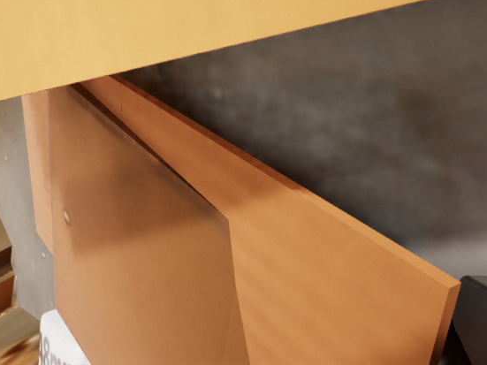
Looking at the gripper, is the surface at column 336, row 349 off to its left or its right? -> Right
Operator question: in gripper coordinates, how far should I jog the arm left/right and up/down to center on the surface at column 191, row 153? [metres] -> Left: 0.005 metres, then up: 0.015 metres
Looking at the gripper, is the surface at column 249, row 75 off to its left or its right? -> Right
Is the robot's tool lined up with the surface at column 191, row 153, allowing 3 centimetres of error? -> Yes
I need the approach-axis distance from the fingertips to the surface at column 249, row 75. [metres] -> About 0.062 metres
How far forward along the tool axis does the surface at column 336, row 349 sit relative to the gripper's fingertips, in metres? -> About 0.006 metres
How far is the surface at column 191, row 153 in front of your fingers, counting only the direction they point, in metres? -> About 0.052 metres
